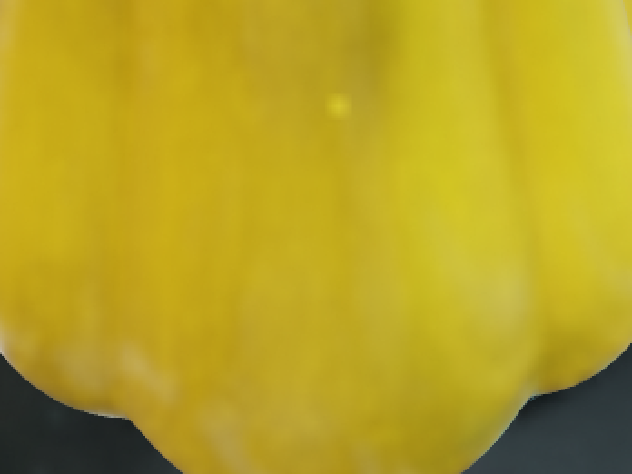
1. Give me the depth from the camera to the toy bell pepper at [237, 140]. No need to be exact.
10 centimetres
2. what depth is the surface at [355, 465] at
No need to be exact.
12 centimetres
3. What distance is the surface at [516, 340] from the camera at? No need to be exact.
12 centimetres
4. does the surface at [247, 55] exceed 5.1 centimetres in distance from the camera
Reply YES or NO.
YES
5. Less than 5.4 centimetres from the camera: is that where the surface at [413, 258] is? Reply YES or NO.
NO
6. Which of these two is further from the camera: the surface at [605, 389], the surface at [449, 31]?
the surface at [605, 389]
